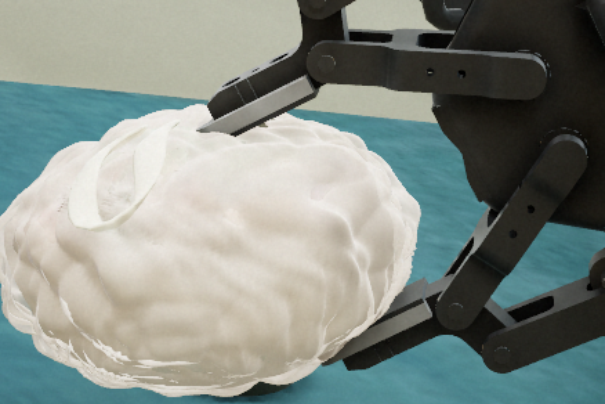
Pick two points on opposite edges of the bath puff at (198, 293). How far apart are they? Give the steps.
Actual size: about 7.6 cm
Edges: (189, 394), (214, 132)
Size in the image = sqrt((214 - 189)^2 + (394 - 132)^2) = 263 px
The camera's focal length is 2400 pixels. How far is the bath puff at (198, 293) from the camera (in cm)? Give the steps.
Depth = focal length * actual size / size in the image = 2400 * 7.6 / 263 = 69.4 cm
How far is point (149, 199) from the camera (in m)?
0.679
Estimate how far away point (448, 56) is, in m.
0.685
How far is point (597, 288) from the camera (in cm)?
71.0
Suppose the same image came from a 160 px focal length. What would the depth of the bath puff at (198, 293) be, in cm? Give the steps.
Depth = focal length * actual size / size in the image = 160 * 7.6 / 263 = 4.6 cm
